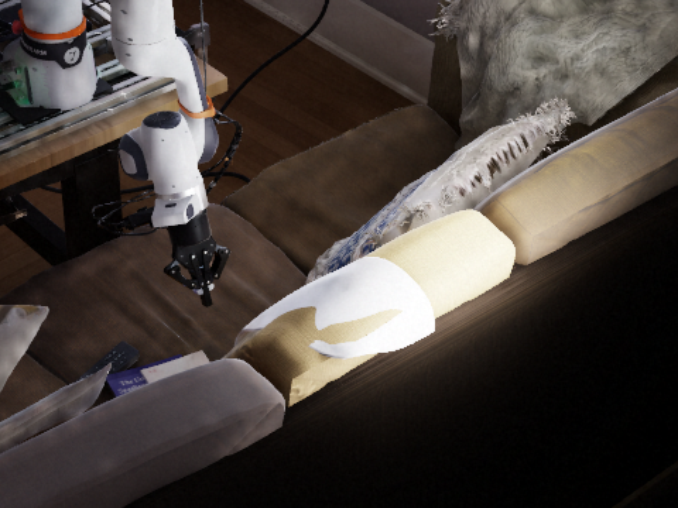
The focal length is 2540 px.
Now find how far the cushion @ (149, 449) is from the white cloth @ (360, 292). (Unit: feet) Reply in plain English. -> It's about 1.6 ft.
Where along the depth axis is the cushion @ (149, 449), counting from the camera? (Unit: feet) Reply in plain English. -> I'd estimate 12.7 ft.
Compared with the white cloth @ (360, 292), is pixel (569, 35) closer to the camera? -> No.
